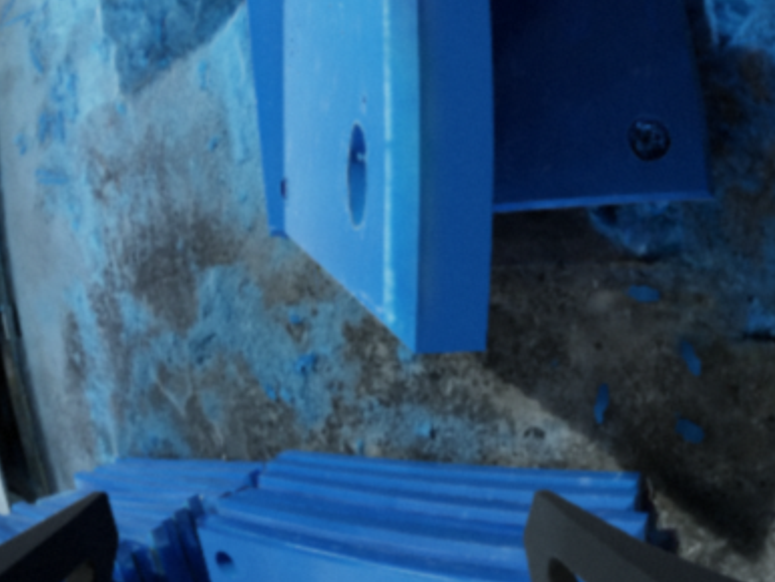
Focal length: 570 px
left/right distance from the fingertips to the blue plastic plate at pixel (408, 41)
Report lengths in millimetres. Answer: Right 24 millimetres
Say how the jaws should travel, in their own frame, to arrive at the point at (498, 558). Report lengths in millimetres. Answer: Right 160 millimetres, then down 284 millimetres, then forward 251 millimetres
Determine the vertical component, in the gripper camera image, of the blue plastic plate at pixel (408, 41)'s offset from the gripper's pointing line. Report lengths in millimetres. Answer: Up 98 millimetres
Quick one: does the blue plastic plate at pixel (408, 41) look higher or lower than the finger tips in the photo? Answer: Higher
